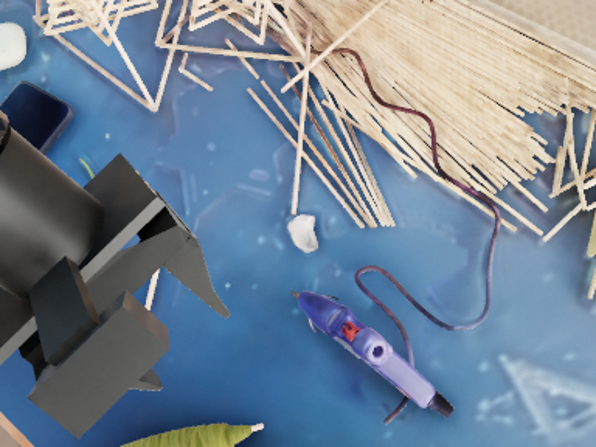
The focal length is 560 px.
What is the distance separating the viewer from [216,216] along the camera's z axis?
0.548 meters

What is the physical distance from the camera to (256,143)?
56.4 cm

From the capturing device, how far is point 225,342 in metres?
0.511

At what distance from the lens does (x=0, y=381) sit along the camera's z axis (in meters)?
0.534

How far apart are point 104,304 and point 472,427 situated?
335 mm

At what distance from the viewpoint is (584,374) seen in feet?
1.507

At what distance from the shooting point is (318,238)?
1.725ft

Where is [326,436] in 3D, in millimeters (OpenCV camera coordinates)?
(24, 180, 476)

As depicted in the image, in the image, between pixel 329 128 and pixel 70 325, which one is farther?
pixel 329 128

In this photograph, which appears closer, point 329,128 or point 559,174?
point 559,174

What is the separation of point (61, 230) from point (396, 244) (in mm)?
336

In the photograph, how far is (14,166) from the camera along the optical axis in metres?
0.223

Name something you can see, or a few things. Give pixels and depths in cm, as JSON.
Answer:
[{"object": "stick ornament", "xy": [78, 6], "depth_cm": 54.9}]

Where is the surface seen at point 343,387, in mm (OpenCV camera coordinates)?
(39, 141, 485)

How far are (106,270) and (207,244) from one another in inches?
11.46

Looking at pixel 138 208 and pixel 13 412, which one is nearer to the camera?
pixel 138 208

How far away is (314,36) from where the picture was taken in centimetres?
58.1

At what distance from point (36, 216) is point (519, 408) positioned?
1.307 feet
